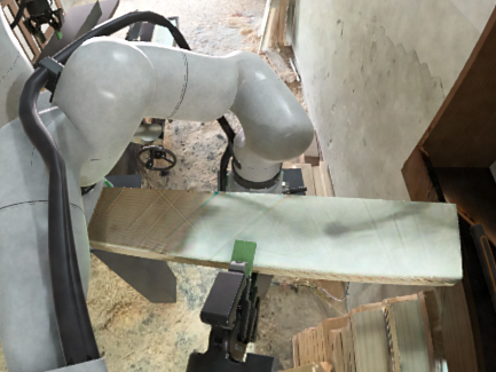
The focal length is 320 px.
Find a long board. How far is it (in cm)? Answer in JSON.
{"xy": [118, 220], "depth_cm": 41.3}
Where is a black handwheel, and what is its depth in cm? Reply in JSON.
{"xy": [148, 165], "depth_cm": 119.5}
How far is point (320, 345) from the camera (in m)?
1.060
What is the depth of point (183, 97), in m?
0.429
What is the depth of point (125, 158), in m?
1.796
